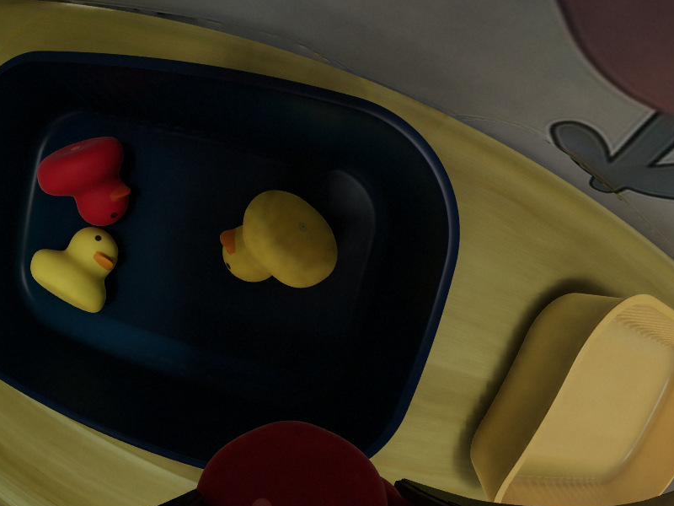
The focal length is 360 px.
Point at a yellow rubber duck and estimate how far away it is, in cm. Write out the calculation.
Pixel: (296, 228)
Endpoints: (244, 214), (318, 282)
Size in the image = sqrt((318 - 244)**2 + (282 - 214)**2) = 100 px
Real size ~ 4.2 cm
Depth = focal length * real size / size in the image = 360 * 4.2 / 100 = 15.1 cm
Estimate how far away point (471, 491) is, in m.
0.191
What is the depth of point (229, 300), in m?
0.184
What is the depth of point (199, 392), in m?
0.176
